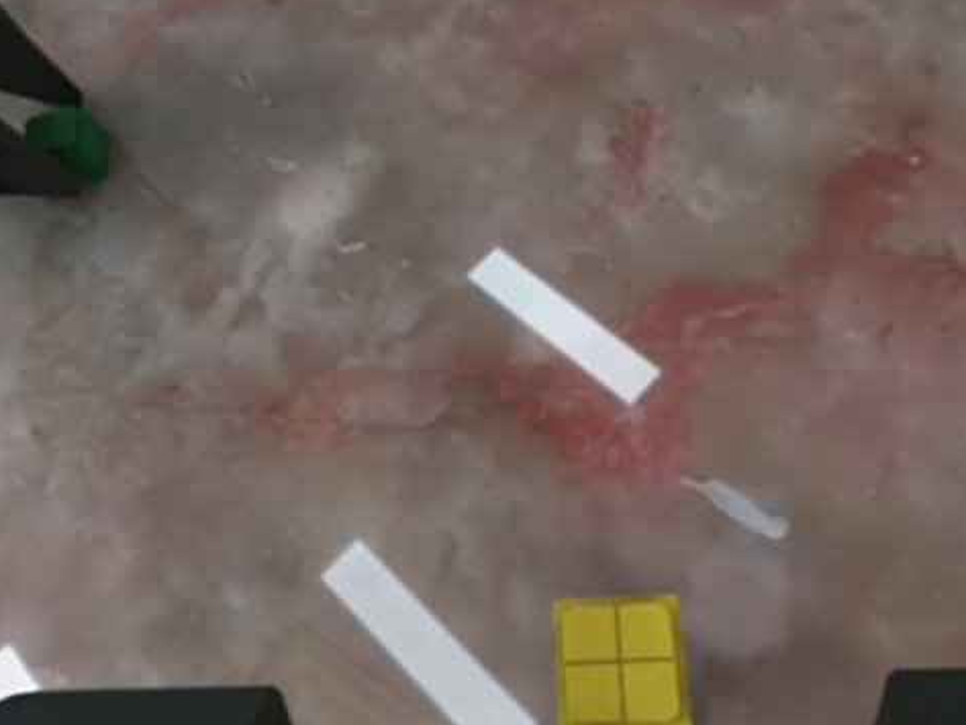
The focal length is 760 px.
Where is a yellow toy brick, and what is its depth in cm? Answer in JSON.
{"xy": [611, 674], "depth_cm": 18.3}
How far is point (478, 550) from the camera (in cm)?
30.0
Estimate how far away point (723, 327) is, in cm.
33.4
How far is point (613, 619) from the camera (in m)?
0.188
